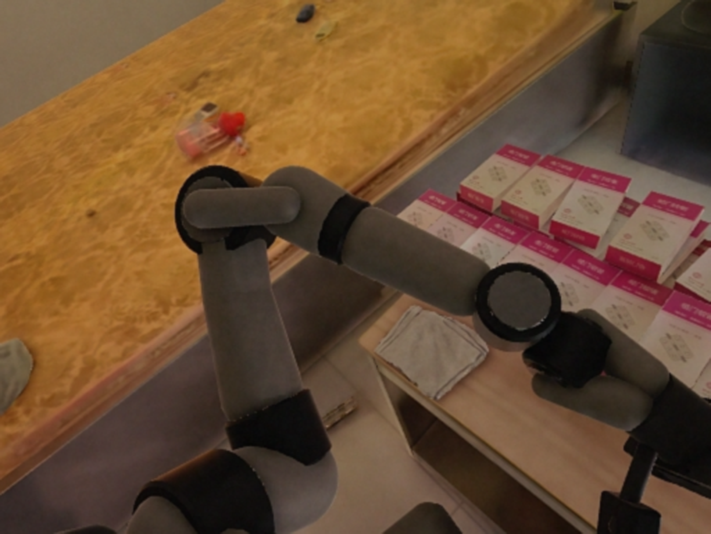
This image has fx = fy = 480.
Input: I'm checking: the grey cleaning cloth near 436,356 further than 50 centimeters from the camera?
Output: Yes
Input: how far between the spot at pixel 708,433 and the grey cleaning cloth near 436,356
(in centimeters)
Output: Around 37.6 centimeters
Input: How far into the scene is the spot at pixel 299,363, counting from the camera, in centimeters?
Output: Around 130.4 centimeters
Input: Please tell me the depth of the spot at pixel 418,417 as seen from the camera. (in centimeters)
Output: Around 101.4 centimeters
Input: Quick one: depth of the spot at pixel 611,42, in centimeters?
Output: Around 152.3 centimeters
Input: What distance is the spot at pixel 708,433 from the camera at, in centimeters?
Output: Around 34.4 centimeters
